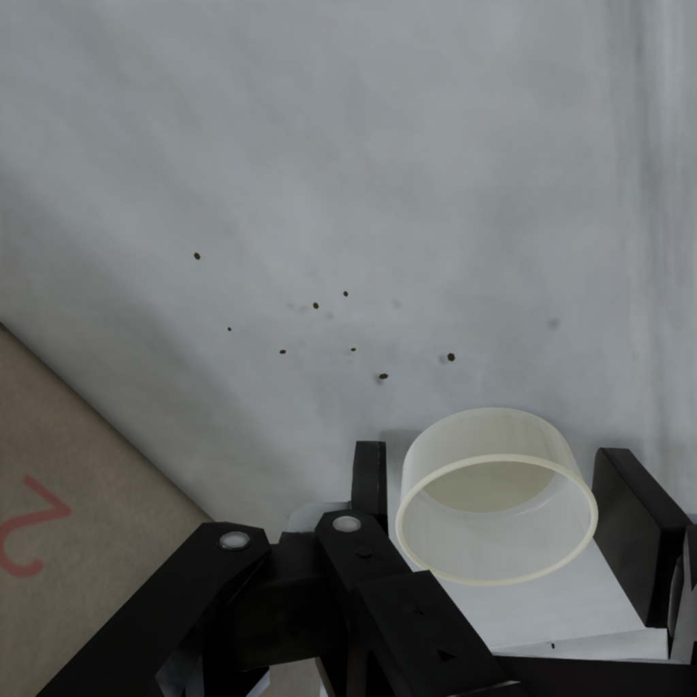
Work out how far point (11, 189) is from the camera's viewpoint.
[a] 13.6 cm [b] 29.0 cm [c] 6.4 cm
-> [a]
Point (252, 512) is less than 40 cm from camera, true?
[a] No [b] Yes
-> [b]
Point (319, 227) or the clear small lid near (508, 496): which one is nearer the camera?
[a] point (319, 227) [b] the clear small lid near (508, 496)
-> [a]
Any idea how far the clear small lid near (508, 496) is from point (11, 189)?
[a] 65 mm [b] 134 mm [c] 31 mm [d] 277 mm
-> [b]
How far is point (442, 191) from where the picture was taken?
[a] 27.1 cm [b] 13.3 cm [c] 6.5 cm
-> [b]
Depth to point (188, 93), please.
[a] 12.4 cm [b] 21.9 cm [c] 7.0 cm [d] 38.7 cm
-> [a]
